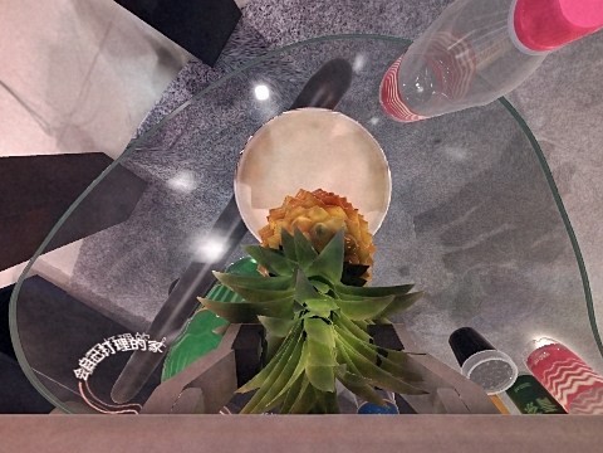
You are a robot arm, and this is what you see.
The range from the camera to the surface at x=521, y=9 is 0.099 m.
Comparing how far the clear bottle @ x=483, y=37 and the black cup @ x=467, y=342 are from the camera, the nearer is the clear bottle.
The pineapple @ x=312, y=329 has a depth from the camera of 0.095 m.
